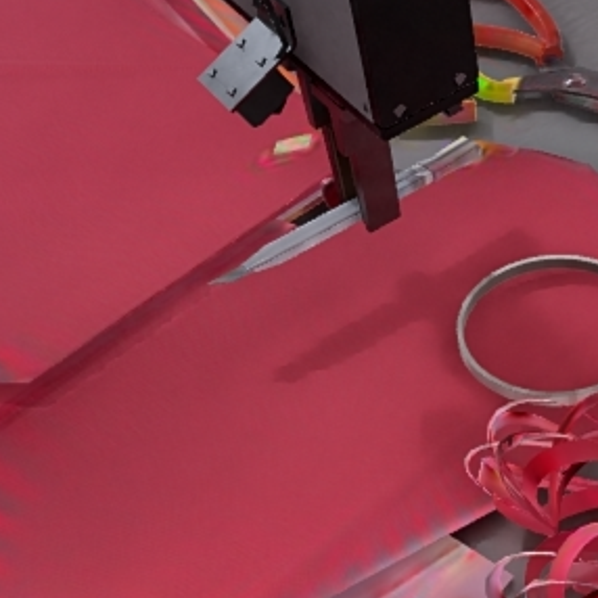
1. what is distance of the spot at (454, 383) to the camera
64.9 cm
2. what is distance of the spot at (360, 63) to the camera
55.9 cm
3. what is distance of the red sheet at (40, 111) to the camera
82.6 cm
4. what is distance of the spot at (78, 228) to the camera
75.5 cm
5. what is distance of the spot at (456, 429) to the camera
62.9 cm
